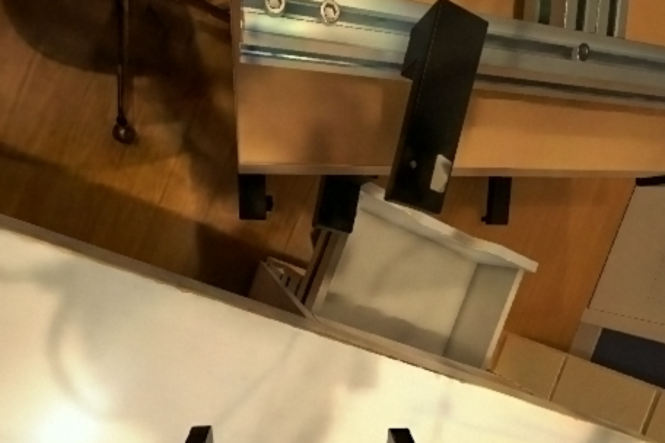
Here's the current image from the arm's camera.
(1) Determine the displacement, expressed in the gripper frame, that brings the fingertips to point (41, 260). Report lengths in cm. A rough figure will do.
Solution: Left 14 centimetres, up 6 centimetres, forward 5 centimetres.
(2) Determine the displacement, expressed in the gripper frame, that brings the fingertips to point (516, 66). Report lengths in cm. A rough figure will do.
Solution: Right 13 centimetres, up 17 centimetres, forward 9 centimetres.
